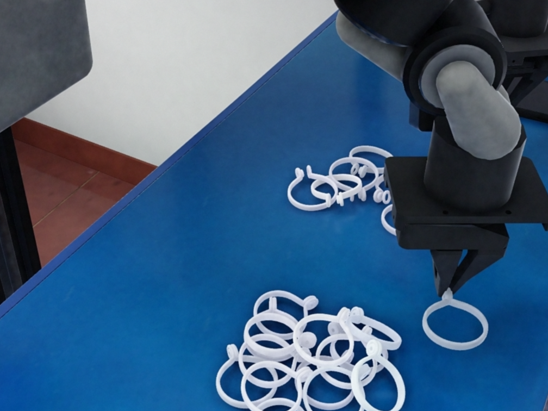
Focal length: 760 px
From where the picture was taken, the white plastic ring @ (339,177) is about 74.5 centimeters away.
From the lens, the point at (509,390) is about 56.0 centimeters away.
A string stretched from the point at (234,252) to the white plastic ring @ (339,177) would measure 14.4 centimeters.
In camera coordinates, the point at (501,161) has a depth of 46.4 centimeters.
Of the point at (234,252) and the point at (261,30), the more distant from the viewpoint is the point at (261,30).
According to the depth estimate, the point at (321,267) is 65.4 centimeters from the camera.
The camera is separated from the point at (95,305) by 61.1 centimeters.
